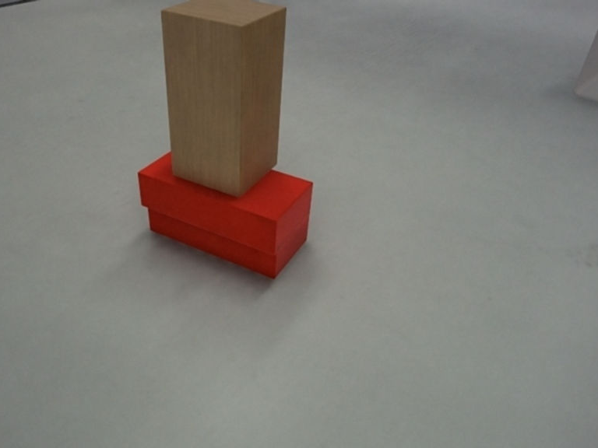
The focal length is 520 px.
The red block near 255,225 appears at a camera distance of 154mm.
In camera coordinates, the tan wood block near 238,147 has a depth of 147mm.
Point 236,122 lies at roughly 143mm from the camera.
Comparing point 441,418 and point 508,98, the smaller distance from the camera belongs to point 441,418.
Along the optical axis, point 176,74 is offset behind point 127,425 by 21mm.
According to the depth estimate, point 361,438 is 126mm from the camera.
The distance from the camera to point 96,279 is 162mm.
